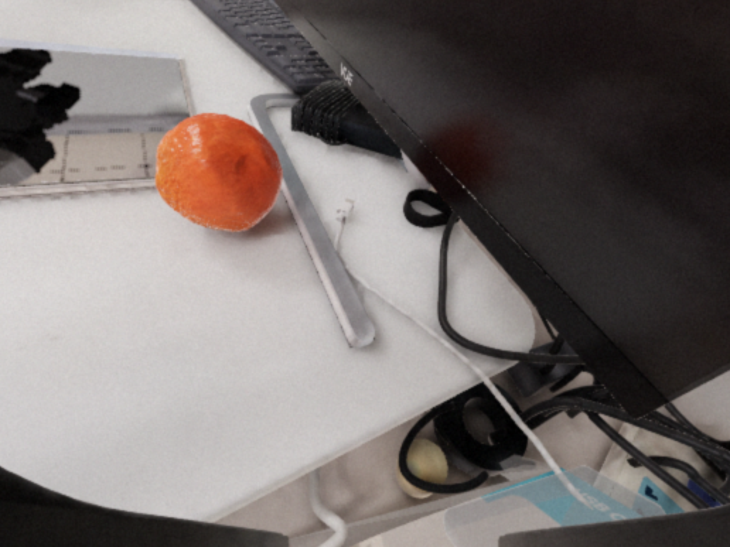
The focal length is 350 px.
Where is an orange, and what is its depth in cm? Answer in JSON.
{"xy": [198, 151], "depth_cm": 19.7}
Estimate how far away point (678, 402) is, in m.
0.281
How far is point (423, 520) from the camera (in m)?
0.182
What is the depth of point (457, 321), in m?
0.244
